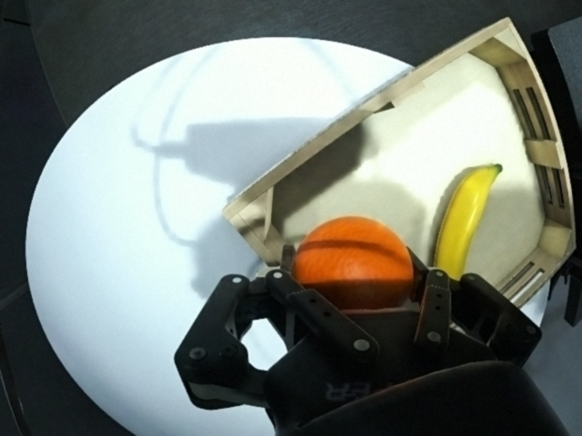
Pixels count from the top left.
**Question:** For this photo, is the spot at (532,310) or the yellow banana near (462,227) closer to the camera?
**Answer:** the yellow banana near (462,227)

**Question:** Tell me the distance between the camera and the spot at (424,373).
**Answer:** 0.061 m

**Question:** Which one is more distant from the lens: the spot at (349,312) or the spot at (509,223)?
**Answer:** the spot at (509,223)

